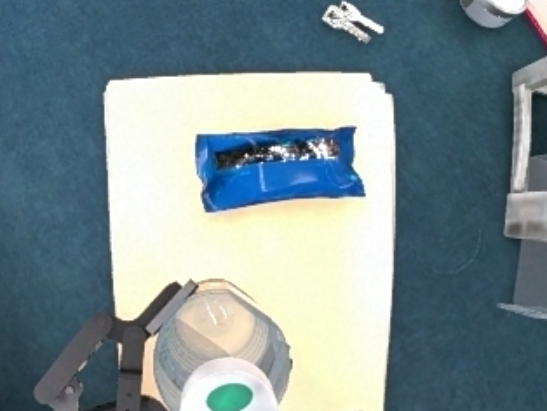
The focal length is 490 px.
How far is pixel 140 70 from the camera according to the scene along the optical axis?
0.37 m

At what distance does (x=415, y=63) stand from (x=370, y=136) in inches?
3.28

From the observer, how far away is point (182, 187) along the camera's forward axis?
0.36 m

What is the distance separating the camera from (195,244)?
36.3cm

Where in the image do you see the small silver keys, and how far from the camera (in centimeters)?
[351,14], 39.2 centimeters

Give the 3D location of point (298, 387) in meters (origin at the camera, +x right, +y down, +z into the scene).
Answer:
(0.022, 0.143, 0.366)

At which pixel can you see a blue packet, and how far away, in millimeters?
[236,180], 354 millimeters

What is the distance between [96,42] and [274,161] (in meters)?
0.18

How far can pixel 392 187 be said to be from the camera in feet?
1.28

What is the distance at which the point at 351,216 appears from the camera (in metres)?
0.38

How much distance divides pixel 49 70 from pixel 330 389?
346 millimetres

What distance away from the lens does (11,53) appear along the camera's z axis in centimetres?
35.9

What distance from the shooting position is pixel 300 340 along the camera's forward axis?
36.8 centimetres

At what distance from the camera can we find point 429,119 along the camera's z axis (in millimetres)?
399

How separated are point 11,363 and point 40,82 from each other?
0.23m

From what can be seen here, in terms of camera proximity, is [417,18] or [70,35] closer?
[70,35]

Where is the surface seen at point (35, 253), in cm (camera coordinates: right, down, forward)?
(-18.7, 3.7, 35.2)
